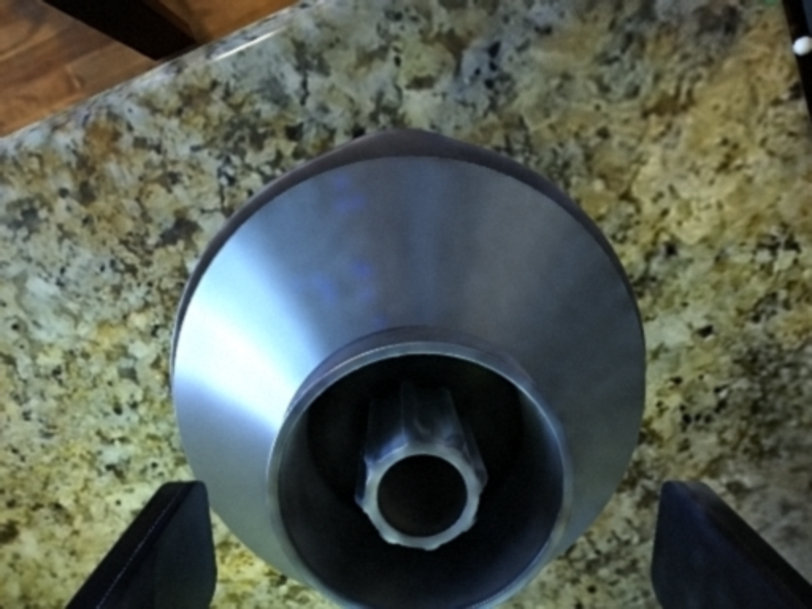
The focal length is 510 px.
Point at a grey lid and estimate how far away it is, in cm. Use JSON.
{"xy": [441, 322], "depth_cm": 9.6}
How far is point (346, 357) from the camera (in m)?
0.087
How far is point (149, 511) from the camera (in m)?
0.074
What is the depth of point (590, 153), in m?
0.241
